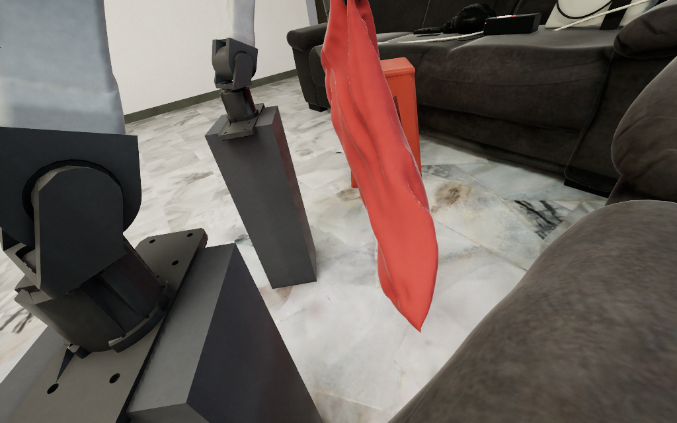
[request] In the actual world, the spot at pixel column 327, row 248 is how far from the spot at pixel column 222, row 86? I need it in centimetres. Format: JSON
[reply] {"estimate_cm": 59}
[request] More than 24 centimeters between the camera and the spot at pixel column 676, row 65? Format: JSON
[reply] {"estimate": true}
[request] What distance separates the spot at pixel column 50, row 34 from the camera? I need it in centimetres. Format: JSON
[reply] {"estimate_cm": 14}
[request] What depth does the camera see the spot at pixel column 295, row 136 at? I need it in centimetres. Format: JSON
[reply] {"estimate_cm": 190}
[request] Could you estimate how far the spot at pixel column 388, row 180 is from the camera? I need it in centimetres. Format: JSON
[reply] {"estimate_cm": 39}
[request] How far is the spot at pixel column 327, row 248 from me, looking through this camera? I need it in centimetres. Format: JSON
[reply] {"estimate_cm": 97}
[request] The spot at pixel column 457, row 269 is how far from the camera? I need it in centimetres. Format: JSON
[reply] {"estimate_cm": 82}
